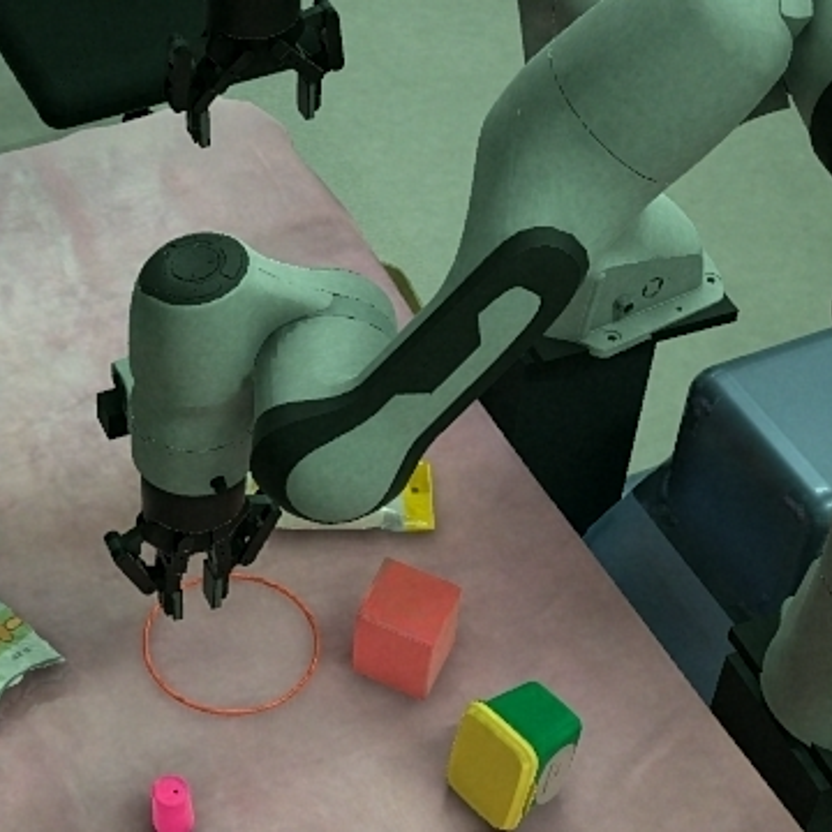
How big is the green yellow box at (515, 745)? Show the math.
Physical size ≈ 10.8 cm
Edge pixels: (462, 799), (561, 700)
Apparent size = √((561 - 462)² + (799 - 700)²) = 140 px
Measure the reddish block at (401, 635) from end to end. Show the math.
Physical size ≈ 9.5 cm
Edge pixels: (382, 681), (429, 573)
Apparent size = √((429 - 382)² + (681 - 573)²) = 118 px
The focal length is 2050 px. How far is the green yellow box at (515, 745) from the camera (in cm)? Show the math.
Depth = focal length × physical size / apparent size = 2050 × 10.8 / 140 = 158.1 cm
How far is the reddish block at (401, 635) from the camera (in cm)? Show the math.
Depth = focal length × physical size / apparent size = 2050 × 9.5 / 118 = 165.0 cm
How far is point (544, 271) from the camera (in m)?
1.185
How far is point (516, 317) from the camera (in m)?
1.203
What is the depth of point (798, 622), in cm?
157.7
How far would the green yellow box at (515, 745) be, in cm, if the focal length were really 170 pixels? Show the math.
Depth = focal length × physical size / apparent size = 170 × 10.8 / 140 = 13.1 cm
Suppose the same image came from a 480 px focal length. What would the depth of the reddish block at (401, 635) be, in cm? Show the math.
Depth = focal length × physical size / apparent size = 480 × 9.5 / 118 = 38.6 cm
